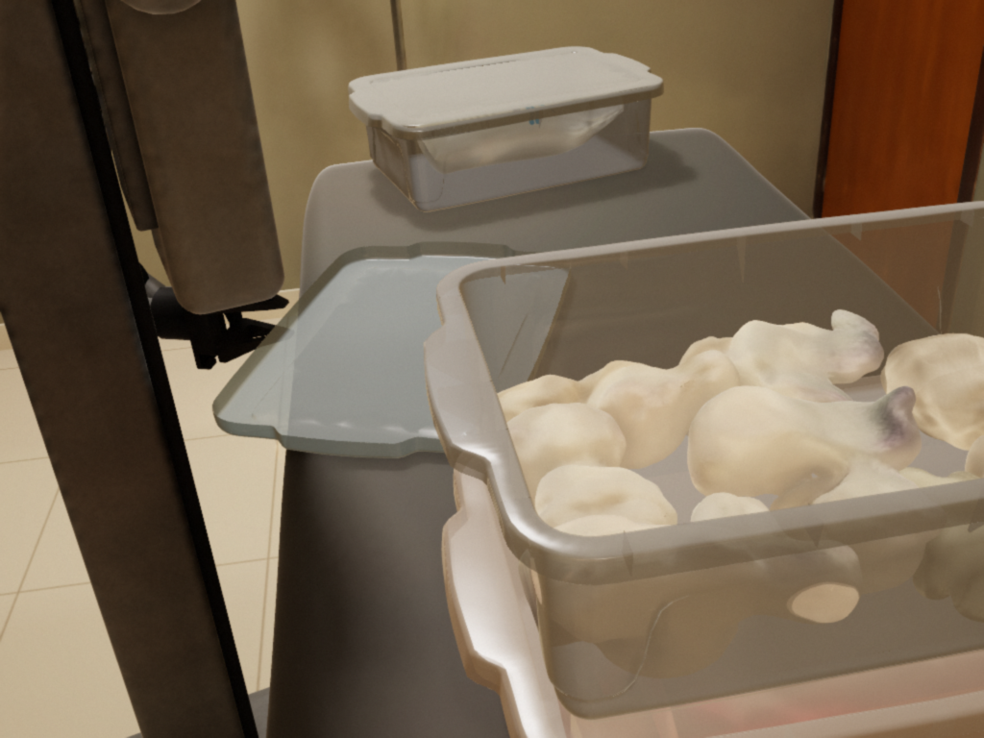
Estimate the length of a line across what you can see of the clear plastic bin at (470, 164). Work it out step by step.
True size: about 37.6 cm
Edges: (379, 170), (648, 145)
Apparent size = sqrt((648 - 379)^2 + (170 - 145)^2) = 270 px
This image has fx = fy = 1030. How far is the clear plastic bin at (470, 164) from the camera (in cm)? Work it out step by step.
Distance = focal length * true size / apparent size = 1030 * 37.6 / 270 = 143.4 cm
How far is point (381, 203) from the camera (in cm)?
140.4
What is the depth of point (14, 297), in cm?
83.1
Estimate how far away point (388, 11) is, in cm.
260.6
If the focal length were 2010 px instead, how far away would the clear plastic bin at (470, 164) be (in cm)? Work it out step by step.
Distance = focal length * true size / apparent size = 2010 * 37.6 / 270 = 279.9 cm
